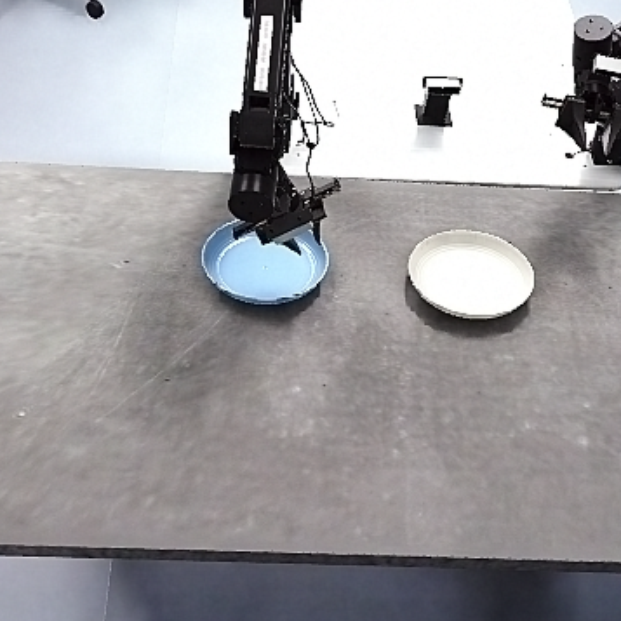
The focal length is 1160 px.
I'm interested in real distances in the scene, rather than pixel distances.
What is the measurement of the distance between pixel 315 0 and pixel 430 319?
3.066 feet

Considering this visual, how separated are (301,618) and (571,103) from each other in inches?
43.28

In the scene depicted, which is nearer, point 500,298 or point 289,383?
point 289,383

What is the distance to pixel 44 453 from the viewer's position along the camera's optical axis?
153.5 cm

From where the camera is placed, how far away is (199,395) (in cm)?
162.1

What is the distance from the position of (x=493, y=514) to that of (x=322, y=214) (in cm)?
49.2

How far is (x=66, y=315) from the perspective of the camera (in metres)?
1.721

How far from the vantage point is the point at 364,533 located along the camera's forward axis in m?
1.468

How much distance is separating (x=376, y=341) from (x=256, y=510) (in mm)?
354

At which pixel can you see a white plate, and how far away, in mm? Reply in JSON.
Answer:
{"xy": [435, 267], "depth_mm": 1836}

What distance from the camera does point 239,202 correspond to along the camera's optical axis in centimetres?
156.7

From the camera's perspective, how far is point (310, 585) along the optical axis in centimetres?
227.7

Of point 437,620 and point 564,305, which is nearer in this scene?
point 564,305

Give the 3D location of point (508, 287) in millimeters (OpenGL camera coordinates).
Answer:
(313, 36, -1810)

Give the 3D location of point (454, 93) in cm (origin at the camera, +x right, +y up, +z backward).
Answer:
(25.4, 38.2, -202.3)

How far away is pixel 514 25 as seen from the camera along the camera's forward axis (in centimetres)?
238.4

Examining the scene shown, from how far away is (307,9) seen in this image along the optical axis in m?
2.374
